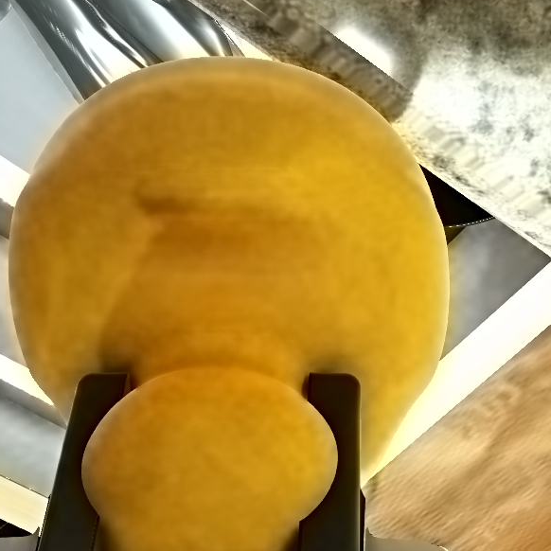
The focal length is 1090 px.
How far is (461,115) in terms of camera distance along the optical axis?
0.201m

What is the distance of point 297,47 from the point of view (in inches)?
7.73

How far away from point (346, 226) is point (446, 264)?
0.99 inches

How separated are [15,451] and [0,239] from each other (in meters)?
0.077

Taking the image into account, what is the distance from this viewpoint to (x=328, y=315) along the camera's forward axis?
142mm

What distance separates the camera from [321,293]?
13.9 cm

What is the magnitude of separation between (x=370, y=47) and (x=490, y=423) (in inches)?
49.69

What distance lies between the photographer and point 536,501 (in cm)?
148.9

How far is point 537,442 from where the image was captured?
1.422 m

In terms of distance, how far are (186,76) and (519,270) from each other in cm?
20.1

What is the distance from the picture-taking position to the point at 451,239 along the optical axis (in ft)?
1.208

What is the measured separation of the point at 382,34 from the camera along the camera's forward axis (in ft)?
0.632

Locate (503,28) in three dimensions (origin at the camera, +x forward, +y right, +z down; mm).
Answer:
(191, 40, -43)

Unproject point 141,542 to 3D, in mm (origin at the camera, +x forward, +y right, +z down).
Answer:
(120, -15, 30)
